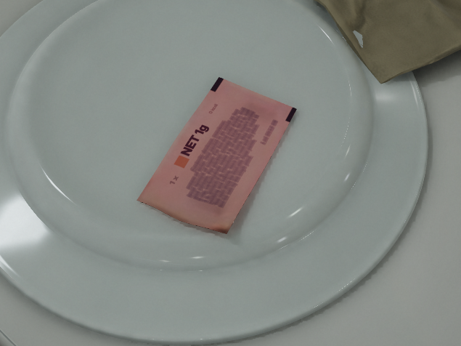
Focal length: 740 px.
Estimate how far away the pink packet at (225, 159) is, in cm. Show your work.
Physical span ~ 3.5 cm
Endpoints: (179, 133), (258, 178)
Apparent span = sqrt((258 - 179)**2 + (178 - 133)**2) = 91 px
Depth = focal length * physical span / apparent span = 740 * 3.5 / 91 = 28.5 cm
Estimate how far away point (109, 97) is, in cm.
29.0
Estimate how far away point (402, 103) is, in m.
0.30
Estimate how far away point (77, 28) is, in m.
0.31
